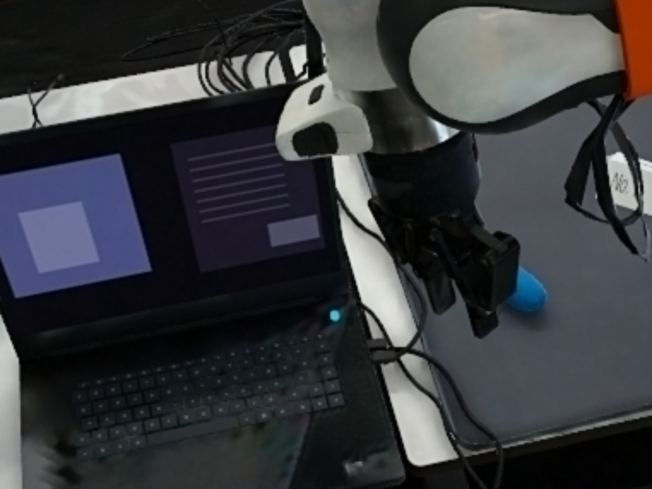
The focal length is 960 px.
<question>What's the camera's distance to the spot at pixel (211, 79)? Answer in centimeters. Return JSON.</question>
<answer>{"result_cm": 148}</answer>
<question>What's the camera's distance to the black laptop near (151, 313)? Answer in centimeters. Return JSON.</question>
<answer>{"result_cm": 113}</answer>
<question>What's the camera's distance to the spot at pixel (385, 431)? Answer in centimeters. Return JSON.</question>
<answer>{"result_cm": 104}</answer>
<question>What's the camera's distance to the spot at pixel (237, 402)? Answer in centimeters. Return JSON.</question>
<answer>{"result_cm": 108}</answer>
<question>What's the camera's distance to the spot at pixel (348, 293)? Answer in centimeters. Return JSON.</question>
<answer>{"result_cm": 117}</answer>
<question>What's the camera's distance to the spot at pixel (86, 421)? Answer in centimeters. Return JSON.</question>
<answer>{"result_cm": 107}</answer>
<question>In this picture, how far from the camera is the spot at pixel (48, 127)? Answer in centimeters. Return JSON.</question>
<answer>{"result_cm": 100}</answer>
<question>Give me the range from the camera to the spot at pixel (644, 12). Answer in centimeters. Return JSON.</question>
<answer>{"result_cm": 42}</answer>
